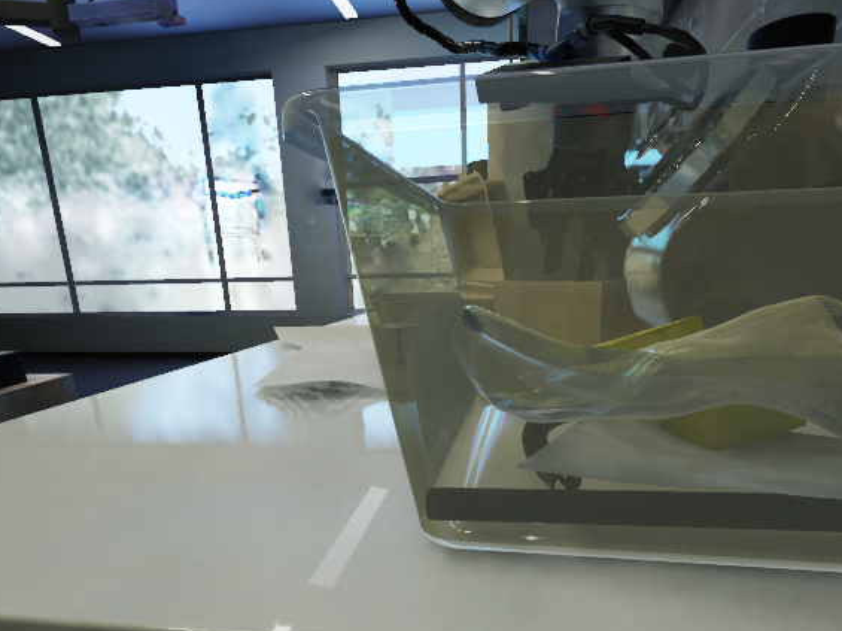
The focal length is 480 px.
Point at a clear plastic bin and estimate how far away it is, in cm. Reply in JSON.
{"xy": [717, 311], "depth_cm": 10.5}
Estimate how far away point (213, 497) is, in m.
0.178
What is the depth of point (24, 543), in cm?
15.0
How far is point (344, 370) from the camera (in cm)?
38.4
